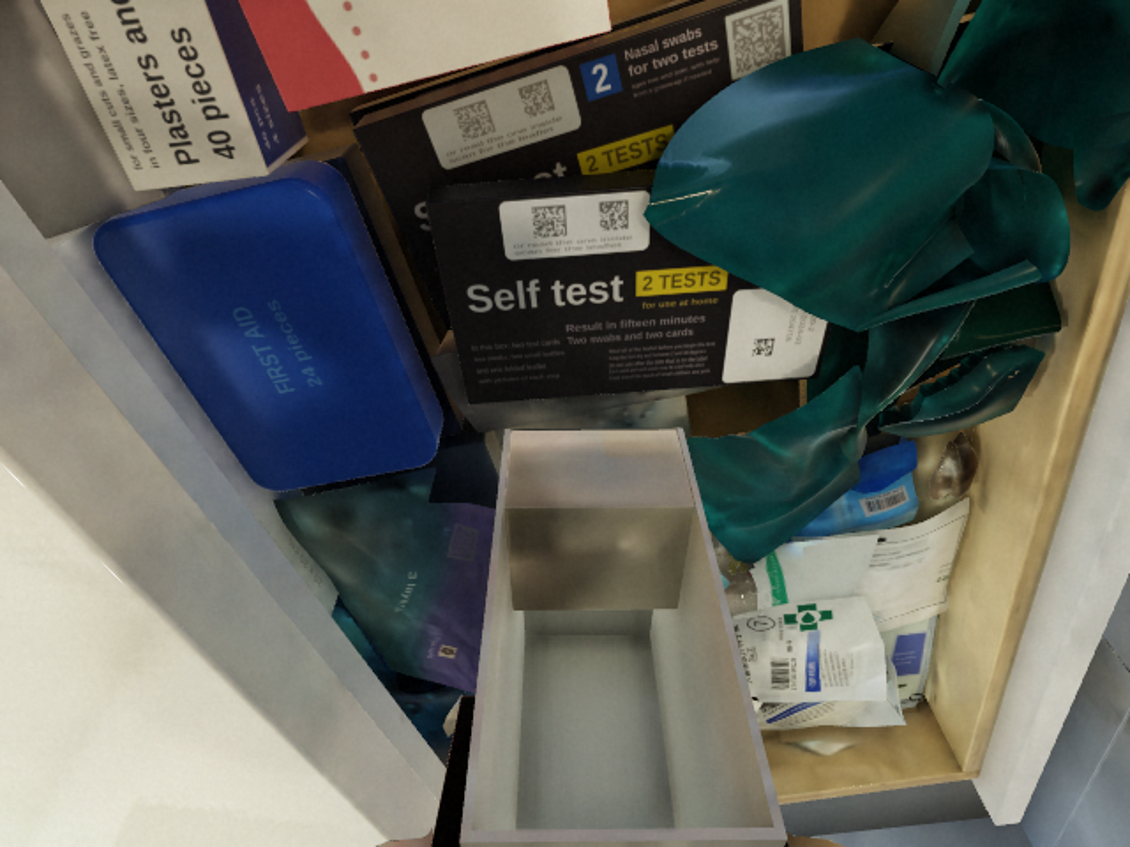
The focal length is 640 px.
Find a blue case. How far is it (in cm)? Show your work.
Pixel: (265, 374)
Edges: (179, 377), (391, 289)
Apparent size = sqrt((391 - 179)^2 + (377 - 289)^2) = 230 px
Real size: about 11.0 cm
Depth = focal length * real size / apparent size = 640 * 11.0 / 230 = 30.6 cm
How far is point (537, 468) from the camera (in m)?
0.12
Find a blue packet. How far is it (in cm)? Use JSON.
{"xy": [873, 479], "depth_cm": 39.1}
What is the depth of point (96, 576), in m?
0.18
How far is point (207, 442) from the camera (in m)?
0.32
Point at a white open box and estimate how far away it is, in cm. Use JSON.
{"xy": [588, 690], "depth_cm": 16.2}
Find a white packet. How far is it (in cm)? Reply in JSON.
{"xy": [906, 576], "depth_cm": 43.5}
